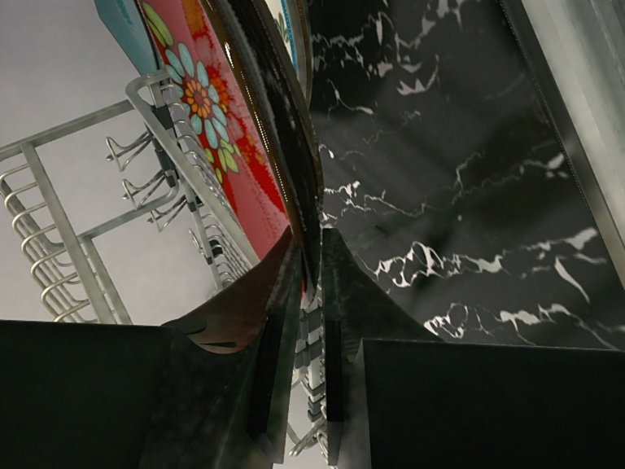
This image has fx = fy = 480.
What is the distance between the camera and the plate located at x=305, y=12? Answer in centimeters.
27.2 centimeters
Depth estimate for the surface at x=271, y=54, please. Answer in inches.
4.5 inches
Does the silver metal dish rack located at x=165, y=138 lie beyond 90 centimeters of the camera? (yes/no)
no
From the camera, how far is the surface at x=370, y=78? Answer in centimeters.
28.4 centimeters
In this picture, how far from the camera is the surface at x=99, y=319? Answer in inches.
13.7 inches
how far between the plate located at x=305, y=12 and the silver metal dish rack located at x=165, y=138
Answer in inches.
8.2 inches
